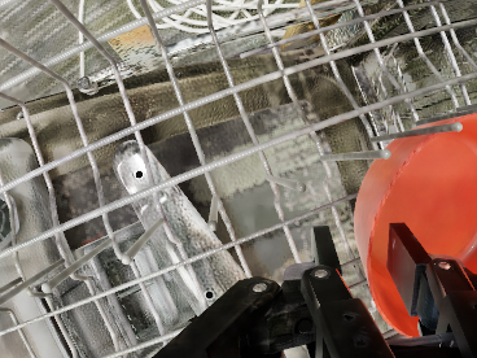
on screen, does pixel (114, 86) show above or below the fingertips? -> above
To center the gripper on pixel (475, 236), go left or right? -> right
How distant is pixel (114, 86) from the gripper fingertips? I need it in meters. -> 0.33 meters
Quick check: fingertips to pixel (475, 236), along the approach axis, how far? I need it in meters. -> 0.06 meters
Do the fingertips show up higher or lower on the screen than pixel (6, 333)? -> higher
